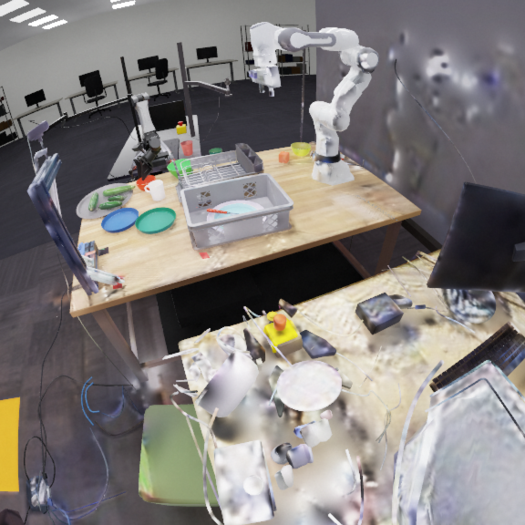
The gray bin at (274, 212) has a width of 1.3 feet.
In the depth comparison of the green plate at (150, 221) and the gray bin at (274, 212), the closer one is the gray bin.
